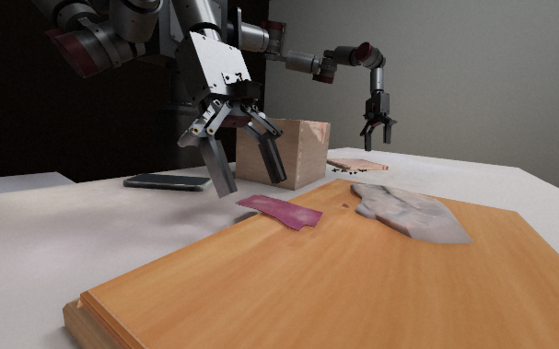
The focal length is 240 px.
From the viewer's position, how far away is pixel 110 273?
19.4 centimetres

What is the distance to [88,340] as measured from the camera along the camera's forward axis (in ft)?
0.398

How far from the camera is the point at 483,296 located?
157mm

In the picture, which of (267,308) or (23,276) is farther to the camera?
(23,276)

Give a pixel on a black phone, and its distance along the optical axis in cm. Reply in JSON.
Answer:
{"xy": [188, 182], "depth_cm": 42.7}

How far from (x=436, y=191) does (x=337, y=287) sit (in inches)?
19.53

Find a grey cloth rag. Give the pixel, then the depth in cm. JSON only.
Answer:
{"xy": [432, 219], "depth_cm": 25.3}

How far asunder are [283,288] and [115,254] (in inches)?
6.53

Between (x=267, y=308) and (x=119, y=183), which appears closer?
(x=267, y=308)

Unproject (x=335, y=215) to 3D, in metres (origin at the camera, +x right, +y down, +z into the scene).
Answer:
(0.067, 0.049, 0.282)

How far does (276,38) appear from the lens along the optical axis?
111.6 centimetres

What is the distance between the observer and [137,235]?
25.7cm

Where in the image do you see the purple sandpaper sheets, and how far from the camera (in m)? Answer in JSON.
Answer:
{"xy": [303, 215], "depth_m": 0.269}

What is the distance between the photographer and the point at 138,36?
45.6 centimetres

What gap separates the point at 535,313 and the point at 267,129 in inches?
11.72

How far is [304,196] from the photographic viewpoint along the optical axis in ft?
1.145

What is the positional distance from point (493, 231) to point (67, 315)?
0.382 metres

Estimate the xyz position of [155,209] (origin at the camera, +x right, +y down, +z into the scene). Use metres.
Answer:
(-0.169, 0.048, 0.329)

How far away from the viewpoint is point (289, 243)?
0.689 feet

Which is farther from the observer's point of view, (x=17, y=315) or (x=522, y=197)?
(x=522, y=197)
